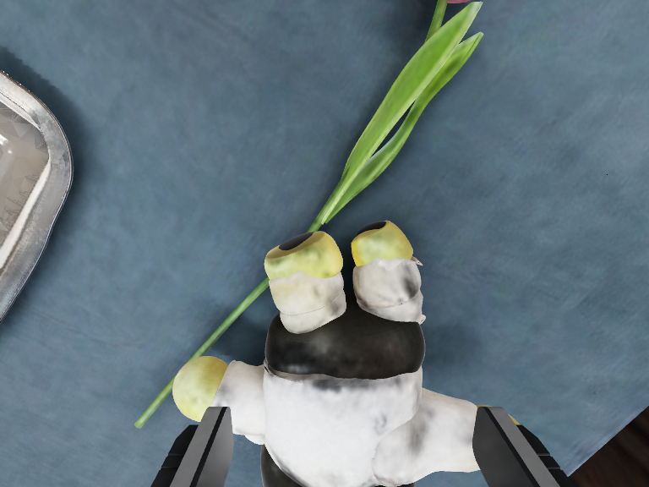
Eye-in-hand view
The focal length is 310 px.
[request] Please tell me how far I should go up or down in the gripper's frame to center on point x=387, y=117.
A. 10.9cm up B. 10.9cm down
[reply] A. 10.9cm up
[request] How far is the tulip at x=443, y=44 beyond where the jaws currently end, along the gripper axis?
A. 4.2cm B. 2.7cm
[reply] A. 4.2cm
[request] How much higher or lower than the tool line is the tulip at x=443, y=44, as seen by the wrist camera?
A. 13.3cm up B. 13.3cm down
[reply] A. 13.3cm up
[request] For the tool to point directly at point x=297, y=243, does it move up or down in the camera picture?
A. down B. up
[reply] B. up
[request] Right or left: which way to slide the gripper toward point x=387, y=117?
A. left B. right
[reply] B. right
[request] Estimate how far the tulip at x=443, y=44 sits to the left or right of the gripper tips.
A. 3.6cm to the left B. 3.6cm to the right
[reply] B. 3.6cm to the right
